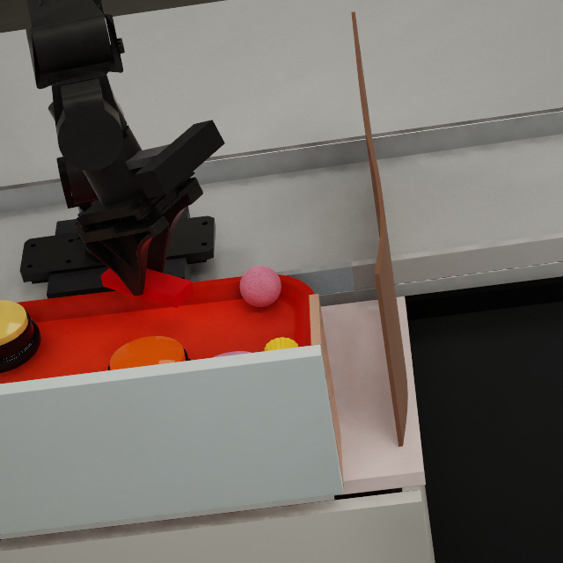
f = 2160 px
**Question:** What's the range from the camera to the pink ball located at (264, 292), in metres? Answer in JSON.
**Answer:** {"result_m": 2.1}

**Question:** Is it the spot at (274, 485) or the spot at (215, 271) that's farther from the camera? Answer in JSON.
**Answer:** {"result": "spot at (215, 271)"}

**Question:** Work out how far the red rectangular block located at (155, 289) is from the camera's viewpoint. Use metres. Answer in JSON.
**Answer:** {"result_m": 2.0}

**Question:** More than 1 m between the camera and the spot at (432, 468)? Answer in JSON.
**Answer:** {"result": true}

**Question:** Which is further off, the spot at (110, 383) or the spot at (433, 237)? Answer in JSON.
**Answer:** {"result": "spot at (433, 237)"}

